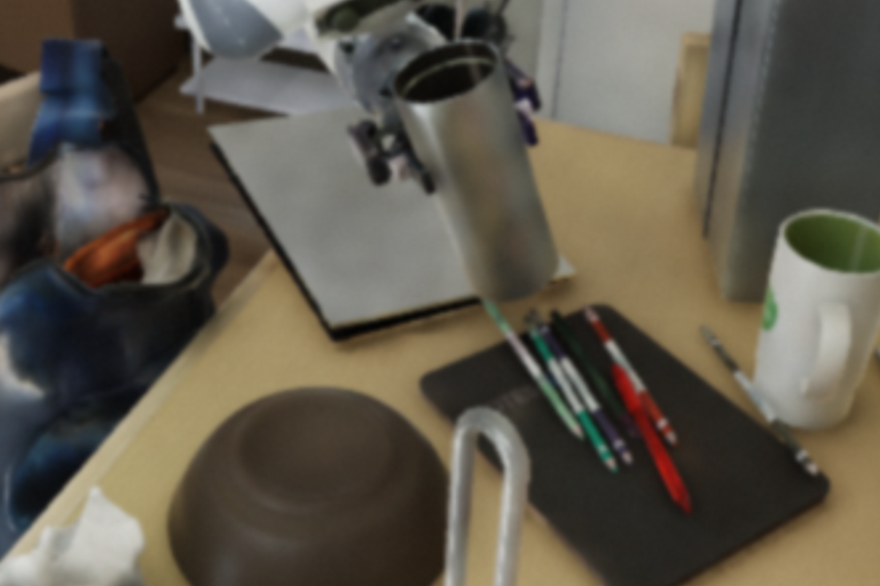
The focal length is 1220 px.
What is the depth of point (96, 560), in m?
0.711
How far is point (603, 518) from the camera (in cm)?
82.1
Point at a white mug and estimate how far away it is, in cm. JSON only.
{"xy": [812, 330], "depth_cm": 86.8}
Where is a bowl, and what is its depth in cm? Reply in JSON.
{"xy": [361, 505], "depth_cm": 76.4}
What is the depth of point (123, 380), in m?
0.960
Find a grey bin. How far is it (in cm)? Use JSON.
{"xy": [772, 133], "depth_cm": 95.9}
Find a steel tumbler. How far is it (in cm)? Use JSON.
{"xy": [483, 173], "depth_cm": 85.6}
